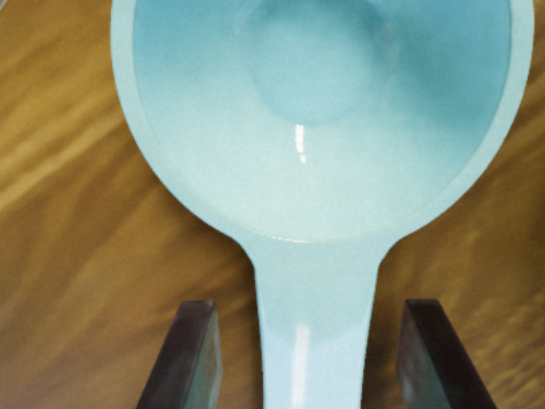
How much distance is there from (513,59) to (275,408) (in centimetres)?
8.3

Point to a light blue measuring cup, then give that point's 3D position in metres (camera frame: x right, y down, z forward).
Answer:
(251, 68), at (-0.004, -0.030, 0.092)

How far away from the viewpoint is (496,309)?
0.105 metres

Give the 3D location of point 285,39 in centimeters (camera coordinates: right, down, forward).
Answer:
(0.3, -3.6, 8.9)

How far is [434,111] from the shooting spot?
8.1cm

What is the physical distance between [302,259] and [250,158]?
29 millimetres

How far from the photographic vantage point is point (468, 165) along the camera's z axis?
0.216 feet

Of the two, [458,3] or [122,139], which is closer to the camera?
[458,3]

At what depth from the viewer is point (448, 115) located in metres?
0.077

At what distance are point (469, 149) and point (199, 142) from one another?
50 millimetres

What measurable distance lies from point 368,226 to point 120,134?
0.211 feet

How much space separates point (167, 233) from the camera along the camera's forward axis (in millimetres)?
106

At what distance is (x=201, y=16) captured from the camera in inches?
3.18

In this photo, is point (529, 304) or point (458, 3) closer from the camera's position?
point (458, 3)

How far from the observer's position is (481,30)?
0.067 metres

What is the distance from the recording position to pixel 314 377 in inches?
3.37

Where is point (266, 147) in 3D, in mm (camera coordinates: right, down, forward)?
(-1, -13, 94)

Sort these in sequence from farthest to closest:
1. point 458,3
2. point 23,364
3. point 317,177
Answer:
point 23,364, point 317,177, point 458,3
